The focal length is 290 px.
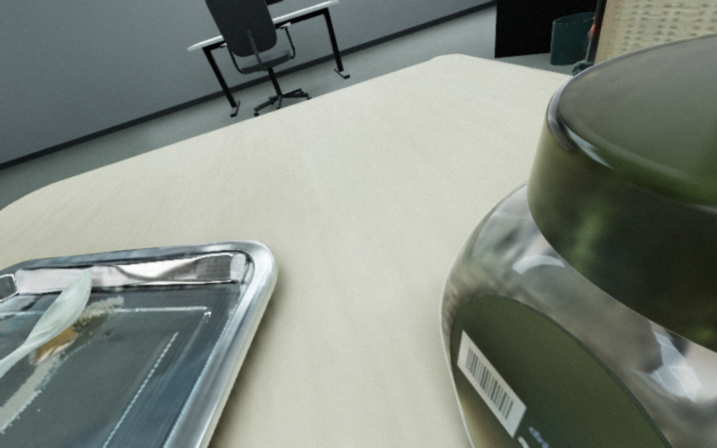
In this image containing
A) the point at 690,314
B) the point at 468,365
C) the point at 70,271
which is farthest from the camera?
the point at 70,271

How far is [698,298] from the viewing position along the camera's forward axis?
3.4 centimetres

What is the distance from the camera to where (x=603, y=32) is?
740 millimetres

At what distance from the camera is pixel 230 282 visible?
6.95 inches

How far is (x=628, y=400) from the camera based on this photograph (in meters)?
0.043

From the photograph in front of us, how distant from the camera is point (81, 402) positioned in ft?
0.454

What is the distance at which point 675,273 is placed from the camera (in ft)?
0.114

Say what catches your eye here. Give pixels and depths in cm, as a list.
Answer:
- white spoon (60, 320): 18.5 cm

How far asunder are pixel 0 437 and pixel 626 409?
0.769 ft

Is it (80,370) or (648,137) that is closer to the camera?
(648,137)

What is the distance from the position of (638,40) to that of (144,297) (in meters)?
1.038

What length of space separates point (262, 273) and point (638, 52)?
15.6 centimetres

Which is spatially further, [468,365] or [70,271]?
[70,271]

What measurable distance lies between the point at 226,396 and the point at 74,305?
15.7 centimetres

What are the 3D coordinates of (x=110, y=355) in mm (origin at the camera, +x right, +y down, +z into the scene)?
(-132, 70, 157)

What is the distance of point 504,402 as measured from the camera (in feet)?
0.227

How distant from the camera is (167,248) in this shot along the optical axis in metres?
0.197

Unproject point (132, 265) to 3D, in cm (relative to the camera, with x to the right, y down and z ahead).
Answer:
(-15.1, 2.8, 19.7)
